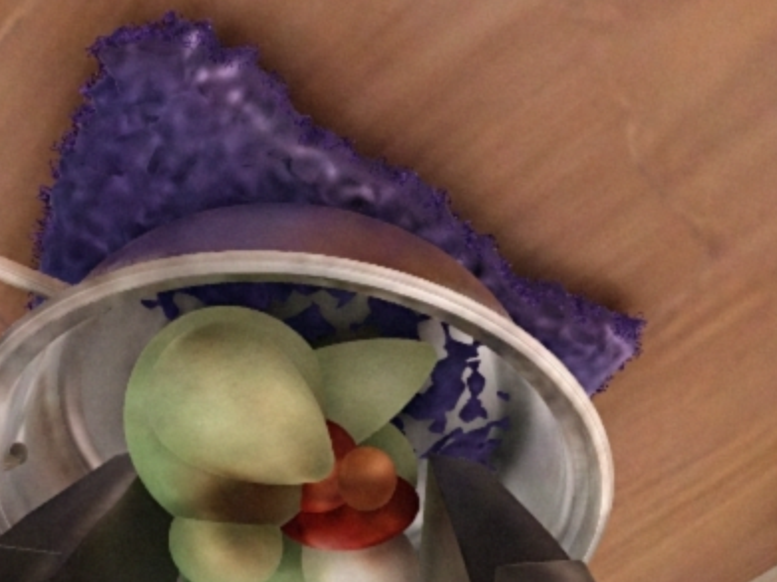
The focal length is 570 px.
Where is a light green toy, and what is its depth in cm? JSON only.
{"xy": [201, 398], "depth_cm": 6.0}
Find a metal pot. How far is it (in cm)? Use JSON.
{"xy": [64, 384], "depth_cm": 9.8}
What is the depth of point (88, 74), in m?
0.076
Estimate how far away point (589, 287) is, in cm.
10.4
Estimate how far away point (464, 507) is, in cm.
7.5
